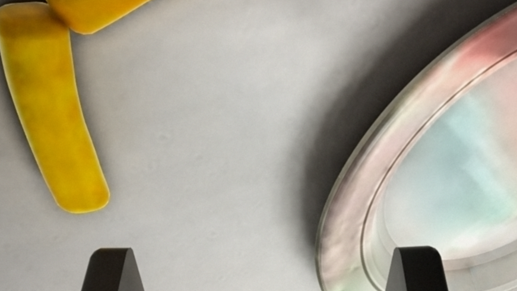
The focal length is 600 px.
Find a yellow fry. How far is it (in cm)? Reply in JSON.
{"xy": [41, 65], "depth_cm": 12.0}
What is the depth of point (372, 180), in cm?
17.3
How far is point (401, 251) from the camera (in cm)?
9.7
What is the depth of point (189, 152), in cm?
16.5
